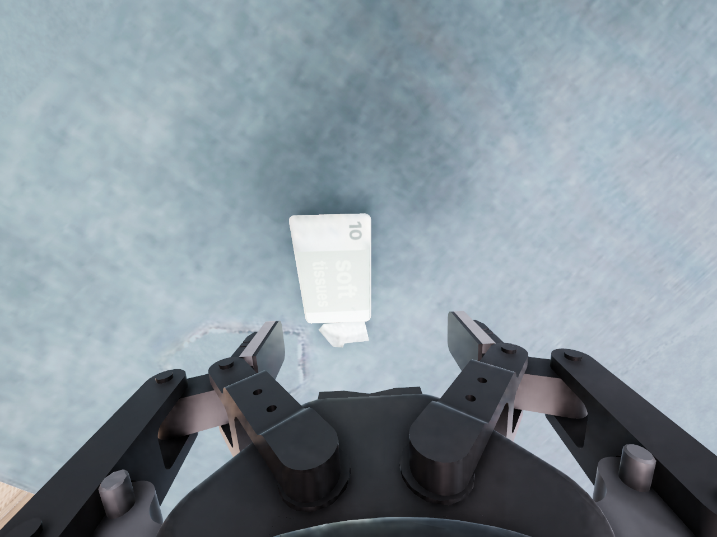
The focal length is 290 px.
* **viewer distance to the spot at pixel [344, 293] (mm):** 205
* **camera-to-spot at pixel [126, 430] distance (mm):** 74
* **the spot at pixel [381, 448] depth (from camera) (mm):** 66
